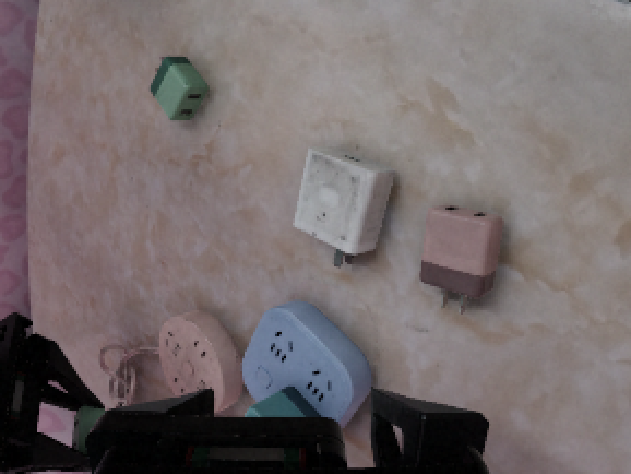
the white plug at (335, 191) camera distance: 328 mm.
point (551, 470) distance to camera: 287 mm.
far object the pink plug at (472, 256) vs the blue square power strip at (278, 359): The blue square power strip.
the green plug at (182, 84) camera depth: 414 mm.
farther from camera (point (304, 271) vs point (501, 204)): Point (304, 271).
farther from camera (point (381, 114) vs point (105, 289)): Point (105, 289).
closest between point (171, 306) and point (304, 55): Point (304, 55).
